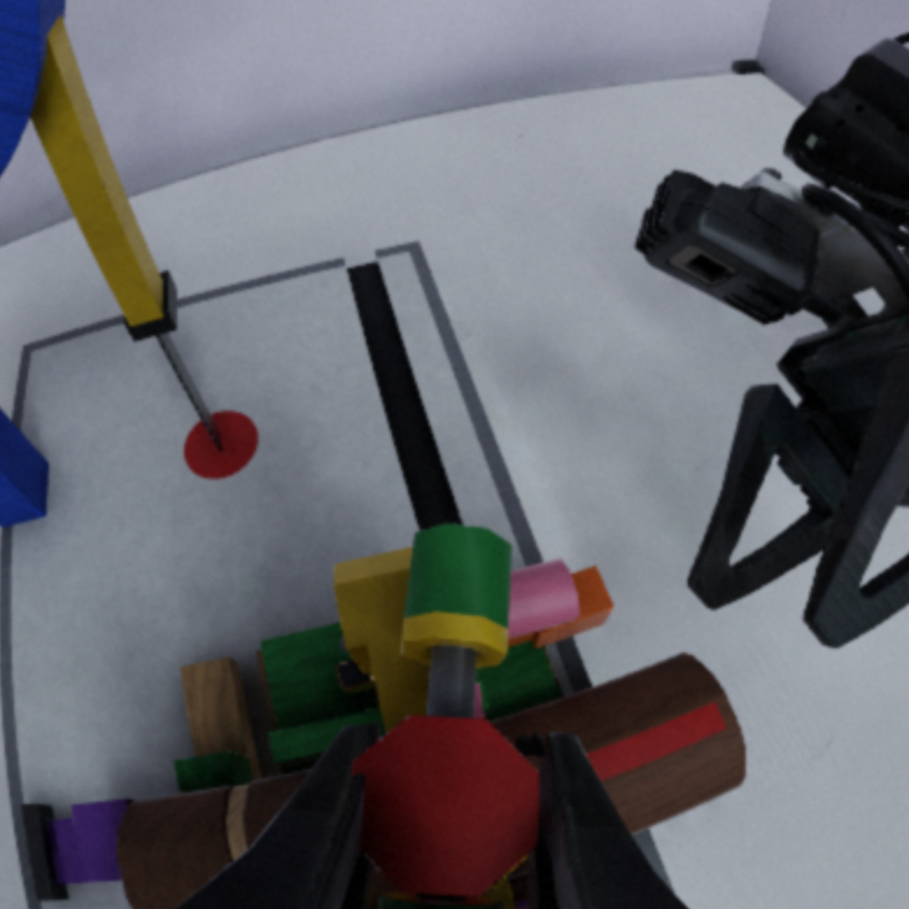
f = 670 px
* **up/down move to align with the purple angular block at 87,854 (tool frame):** down by 8.3 centimeters
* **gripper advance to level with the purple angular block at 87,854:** 1.1 centimeters
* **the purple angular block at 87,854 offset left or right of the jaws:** left by 10.8 centimeters
